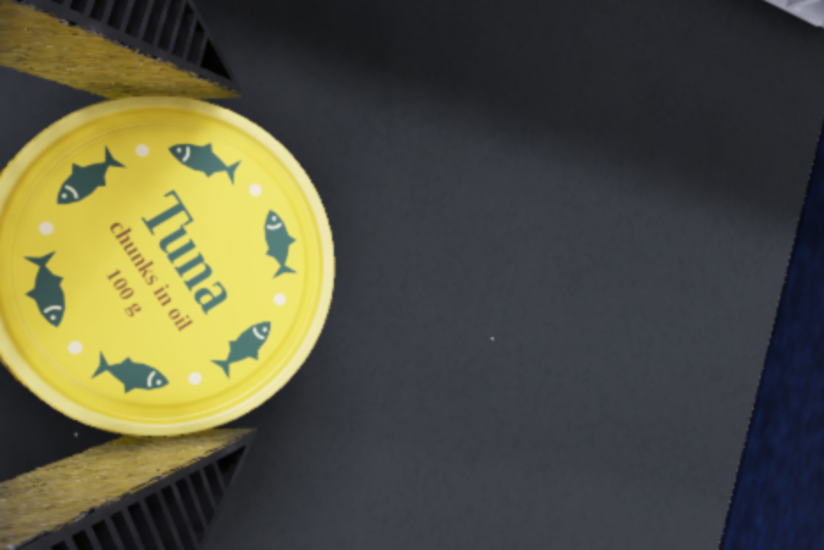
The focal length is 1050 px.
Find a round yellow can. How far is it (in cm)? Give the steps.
Location: (134, 222)
Opposite edges: (29, 142), (277, 390)
Size in the image = √((277 - 29)² + (390 - 142)²) = 351 px
Real size ≈ 7.1 cm
Distance = focal length · real size / size in the image = 1050 · 7.1 / 351 = 21.2 cm
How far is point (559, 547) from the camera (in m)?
0.330
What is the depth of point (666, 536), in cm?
34.9
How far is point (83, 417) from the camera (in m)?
0.212
